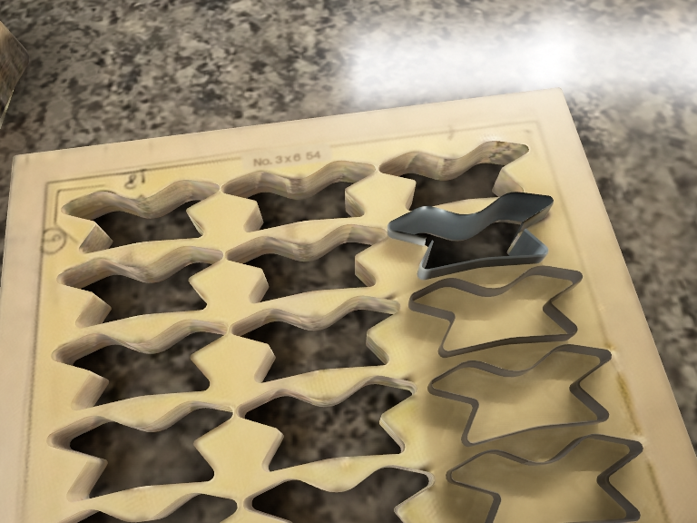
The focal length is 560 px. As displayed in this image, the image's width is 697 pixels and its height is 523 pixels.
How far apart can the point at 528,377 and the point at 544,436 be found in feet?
0.064

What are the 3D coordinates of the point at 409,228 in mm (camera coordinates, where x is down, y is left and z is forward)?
(-13, -24, 220)

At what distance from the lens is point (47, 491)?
179 mm

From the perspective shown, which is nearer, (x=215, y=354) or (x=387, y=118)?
(x=215, y=354)

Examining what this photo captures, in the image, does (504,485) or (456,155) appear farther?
(456,155)

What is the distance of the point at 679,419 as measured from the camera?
18.5 centimetres

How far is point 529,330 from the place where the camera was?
7.77 inches

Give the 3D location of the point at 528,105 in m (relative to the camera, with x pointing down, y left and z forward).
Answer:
(-0.064, -0.075, 0.234)

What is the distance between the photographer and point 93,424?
198 millimetres

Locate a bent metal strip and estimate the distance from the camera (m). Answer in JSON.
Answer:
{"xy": [525, 245], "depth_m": 0.212}

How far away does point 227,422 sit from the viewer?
0.186 metres

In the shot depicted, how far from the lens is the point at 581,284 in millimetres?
204

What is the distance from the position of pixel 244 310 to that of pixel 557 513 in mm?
121

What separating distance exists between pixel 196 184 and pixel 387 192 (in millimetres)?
76

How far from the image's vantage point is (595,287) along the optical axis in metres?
0.203

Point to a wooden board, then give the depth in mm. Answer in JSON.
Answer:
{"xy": [503, 444], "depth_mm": 183}

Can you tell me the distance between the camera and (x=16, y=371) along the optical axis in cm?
19.3

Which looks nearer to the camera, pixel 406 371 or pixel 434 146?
pixel 406 371

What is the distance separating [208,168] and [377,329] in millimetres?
93
